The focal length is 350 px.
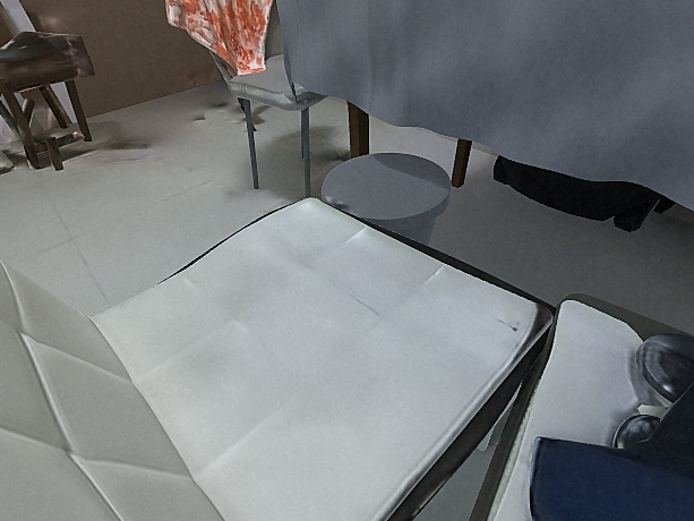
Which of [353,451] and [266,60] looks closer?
[353,451]

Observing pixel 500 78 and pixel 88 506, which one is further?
pixel 500 78

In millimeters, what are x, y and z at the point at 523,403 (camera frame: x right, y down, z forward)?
(176, 143, 345)

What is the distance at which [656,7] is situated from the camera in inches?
14.10

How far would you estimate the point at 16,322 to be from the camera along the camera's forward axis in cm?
27.4

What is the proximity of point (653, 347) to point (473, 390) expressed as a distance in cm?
18.9

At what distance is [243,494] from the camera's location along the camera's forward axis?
0.29 metres

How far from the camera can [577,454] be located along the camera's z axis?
0.28 m

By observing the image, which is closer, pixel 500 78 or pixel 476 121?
pixel 500 78

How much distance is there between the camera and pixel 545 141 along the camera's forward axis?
0.48m

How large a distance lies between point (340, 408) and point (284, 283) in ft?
0.64

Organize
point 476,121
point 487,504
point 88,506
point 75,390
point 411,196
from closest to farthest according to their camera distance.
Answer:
1. point 88,506
2. point 75,390
3. point 487,504
4. point 476,121
5. point 411,196

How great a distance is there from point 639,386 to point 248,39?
4.689 ft

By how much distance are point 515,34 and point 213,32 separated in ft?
3.33

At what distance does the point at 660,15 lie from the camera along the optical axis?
35.8 cm

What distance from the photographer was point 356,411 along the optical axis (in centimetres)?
33.9

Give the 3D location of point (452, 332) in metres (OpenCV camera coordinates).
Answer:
(0.119, 0.083, 0.397)

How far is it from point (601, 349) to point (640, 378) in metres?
0.04

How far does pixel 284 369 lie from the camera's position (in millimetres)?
384

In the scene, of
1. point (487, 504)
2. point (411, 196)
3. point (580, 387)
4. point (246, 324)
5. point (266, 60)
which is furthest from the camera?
point (266, 60)

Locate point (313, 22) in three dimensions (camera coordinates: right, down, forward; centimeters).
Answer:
(-6.8, -47.2, 73.1)

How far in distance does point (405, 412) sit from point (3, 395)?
0.960 feet

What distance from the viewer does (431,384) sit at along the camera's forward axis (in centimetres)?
34.9
